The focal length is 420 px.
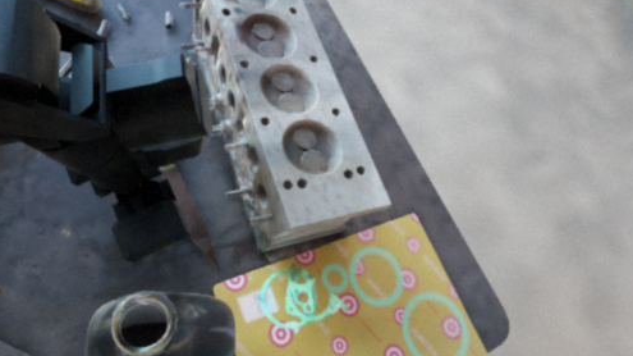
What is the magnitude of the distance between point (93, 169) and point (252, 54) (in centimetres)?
22.7

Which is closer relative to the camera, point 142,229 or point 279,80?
point 142,229

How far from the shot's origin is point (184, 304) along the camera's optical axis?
276 mm

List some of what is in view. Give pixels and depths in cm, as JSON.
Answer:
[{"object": "metal bottle", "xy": [127, 339], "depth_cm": 41.0}]

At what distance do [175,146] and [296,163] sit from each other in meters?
0.13

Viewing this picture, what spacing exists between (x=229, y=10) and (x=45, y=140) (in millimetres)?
288

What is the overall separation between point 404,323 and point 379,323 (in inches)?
1.39

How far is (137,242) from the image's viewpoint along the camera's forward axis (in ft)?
1.18

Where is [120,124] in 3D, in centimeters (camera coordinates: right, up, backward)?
(-13.3, 3.6, -27.9)

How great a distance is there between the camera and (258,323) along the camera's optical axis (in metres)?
0.46

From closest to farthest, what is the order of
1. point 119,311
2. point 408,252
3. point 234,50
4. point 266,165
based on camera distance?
1. point 119,311
2. point 266,165
3. point 234,50
4. point 408,252

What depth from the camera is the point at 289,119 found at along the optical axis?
45.2cm

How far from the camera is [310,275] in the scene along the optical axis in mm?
510

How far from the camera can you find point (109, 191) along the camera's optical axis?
14.70 inches

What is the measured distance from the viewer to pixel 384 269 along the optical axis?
1.805 ft

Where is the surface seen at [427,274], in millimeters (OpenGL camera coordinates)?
(147, -129, -569)

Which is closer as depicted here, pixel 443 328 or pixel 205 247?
pixel 205 247

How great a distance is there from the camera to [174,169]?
0.51 m
